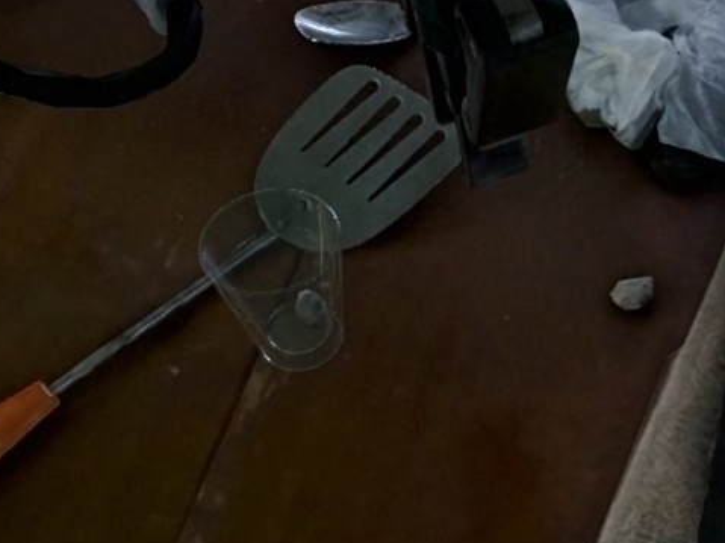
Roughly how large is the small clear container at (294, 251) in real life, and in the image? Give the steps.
Physical size ≈ 7.2 cm
Edges: (268, 189), (272, 364)
Apparent size = √((272 - 268)² + (364 - 189)²) = 175 px
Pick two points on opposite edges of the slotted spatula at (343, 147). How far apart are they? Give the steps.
Physical size ≈ 6.9 cm
Edges: (298, 110), (413, 205)
Apparent size = √((413 - 298)² + (205 - 110)²) = 149 px
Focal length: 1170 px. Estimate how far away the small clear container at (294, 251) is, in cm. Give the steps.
Depth = focal length · physical size / apparent size = 1170 · 7.2 / 175 = 48.1 cm
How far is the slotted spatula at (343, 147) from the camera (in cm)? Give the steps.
Depth = focal length · physical size / apparent size = 1170 · 6.9 / 149 = 54.2 cm
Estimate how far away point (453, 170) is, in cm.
54.5
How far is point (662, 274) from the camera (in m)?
0.506
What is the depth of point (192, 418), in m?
0.473
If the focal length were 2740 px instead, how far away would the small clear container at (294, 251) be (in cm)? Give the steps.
Depth = focal length · physical size / apparent size = 2740 · 7.2 / 175 = 112.7 cm
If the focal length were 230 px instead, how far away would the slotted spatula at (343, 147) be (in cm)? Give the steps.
Depth = focal length · physical size / apparent size = 230 · 6.9 / 149 = 10.7 cm
